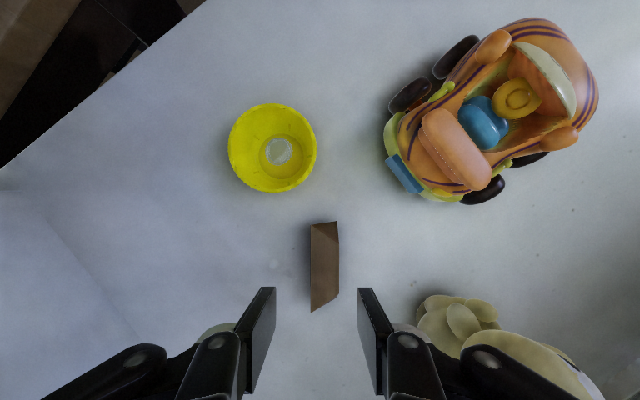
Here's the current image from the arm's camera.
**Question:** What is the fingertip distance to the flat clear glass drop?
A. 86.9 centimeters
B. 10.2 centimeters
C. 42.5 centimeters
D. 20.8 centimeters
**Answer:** B

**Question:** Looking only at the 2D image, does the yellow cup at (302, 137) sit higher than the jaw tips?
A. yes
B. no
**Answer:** A

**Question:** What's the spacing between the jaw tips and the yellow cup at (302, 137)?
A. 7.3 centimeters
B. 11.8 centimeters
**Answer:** B

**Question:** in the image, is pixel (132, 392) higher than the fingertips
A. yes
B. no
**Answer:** B

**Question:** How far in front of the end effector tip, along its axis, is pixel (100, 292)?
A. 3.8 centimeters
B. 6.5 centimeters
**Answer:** B

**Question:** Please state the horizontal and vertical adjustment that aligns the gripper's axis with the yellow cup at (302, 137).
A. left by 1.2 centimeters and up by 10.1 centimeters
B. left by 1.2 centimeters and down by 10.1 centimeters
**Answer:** A

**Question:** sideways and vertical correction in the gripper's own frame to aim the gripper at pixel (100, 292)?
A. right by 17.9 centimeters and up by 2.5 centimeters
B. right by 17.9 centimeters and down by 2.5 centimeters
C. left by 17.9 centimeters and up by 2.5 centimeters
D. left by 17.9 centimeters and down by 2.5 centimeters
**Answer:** D

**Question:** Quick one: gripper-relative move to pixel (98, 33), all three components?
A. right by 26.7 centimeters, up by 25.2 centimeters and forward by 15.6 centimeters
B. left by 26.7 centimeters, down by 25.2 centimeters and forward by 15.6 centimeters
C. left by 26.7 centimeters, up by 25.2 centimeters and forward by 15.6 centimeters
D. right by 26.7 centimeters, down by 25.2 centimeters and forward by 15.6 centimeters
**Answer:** C

